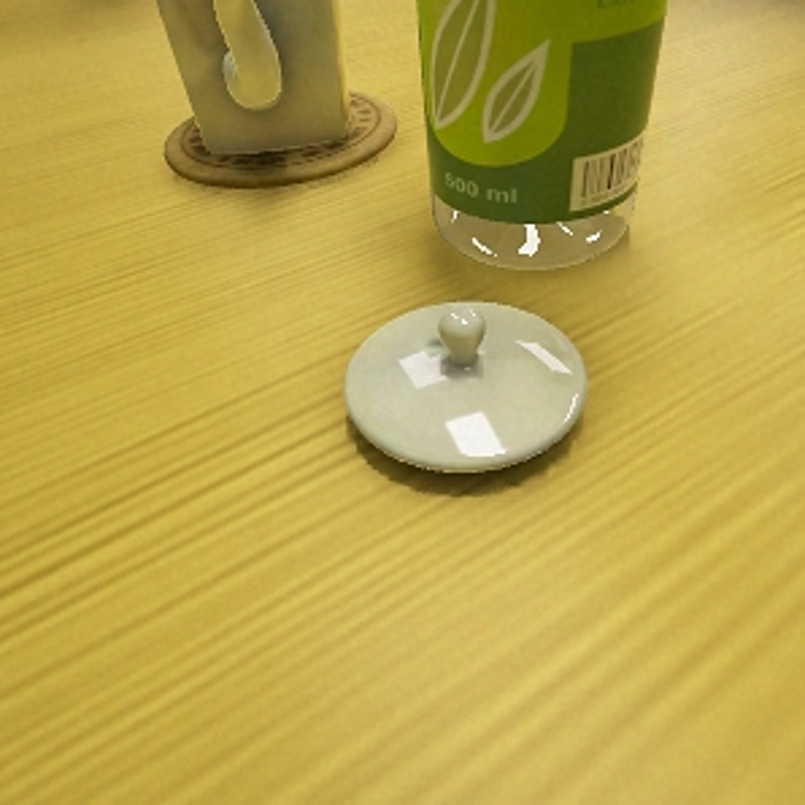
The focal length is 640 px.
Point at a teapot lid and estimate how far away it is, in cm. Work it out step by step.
Position in the image: (490, 403)
Opposite edges: (343, 387), (588, 387)
Size in the image = 588 - 343 = 245 px
Actual size ~ 5.4 cm
Depth = focal length * actual size / size in the image = 640 * 5.4 / 245 = 14.1 cm
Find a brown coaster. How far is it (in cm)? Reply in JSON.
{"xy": [322, 158], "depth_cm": 24.4}
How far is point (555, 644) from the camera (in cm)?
10.7
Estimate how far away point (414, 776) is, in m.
0.094
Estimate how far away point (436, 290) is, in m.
0.185
